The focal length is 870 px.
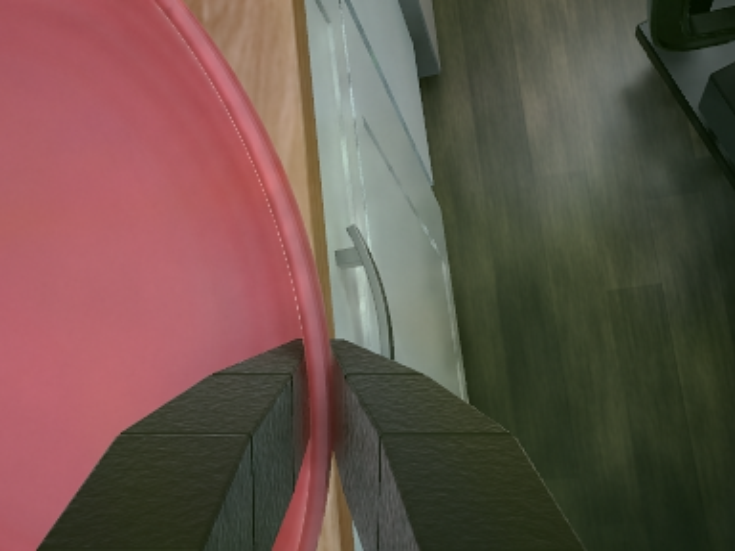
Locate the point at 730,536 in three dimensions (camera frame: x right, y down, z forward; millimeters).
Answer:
(470, 339, 1146)

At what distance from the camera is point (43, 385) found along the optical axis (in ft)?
0.664

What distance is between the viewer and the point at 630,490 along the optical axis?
1.182m

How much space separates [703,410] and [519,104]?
0.513 m

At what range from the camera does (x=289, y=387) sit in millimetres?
131

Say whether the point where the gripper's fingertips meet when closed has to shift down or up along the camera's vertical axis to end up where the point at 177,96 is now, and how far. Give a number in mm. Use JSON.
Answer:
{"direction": "up", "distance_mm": 56}

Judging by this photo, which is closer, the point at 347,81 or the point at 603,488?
the point at 347,81

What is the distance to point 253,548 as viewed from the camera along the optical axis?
113 millimetres

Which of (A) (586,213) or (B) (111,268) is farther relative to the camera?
(A) (586,213)

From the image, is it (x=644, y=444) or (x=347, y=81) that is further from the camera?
(x=644, y=444)

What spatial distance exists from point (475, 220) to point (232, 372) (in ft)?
3.905

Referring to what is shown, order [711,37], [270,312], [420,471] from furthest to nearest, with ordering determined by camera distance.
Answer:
[711,37] → [270,312] → [420,471]

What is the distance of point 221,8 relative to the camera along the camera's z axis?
41.9 centimetres

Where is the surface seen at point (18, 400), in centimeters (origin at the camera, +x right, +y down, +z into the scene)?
(-8.5, 3.1, 20.8)

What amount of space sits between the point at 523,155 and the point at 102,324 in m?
1.174

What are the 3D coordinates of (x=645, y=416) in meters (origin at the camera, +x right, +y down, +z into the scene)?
(0.378, 0.191, 1.198)

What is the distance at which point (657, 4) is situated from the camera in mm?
560

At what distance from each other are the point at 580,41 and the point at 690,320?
0.449m

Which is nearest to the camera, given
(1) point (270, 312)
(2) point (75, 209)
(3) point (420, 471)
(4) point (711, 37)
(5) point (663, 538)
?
(3) point (420, 471)

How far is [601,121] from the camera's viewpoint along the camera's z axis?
1296 millimetres

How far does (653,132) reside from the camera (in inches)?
50.26

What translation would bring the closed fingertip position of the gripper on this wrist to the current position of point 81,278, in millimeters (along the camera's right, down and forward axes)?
(-55, -22, 36)

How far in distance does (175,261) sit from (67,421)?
55mm

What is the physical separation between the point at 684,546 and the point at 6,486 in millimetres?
1107

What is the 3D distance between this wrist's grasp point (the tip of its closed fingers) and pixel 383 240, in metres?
0.590

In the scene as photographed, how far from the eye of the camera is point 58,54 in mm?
178

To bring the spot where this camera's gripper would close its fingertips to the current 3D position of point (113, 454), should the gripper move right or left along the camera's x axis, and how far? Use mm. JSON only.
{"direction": "left", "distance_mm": 22}
